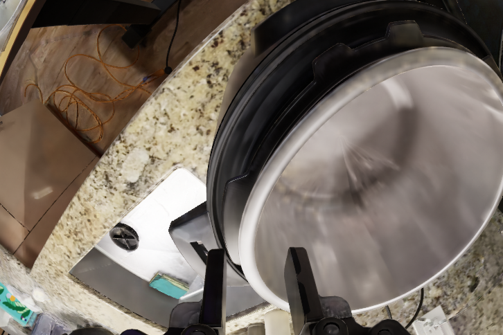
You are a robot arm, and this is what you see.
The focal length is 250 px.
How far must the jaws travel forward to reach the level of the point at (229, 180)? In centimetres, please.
2.3 centimetres
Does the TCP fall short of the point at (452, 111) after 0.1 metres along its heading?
no
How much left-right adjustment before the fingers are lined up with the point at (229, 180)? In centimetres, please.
left by 1.2 centimetres
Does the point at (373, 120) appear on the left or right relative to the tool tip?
right
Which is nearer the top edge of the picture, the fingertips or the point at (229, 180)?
the point at (229, 180)
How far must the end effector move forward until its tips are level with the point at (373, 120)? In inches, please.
5.5 inches
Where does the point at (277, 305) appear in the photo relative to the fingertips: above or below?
below
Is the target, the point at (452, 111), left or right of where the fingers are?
right
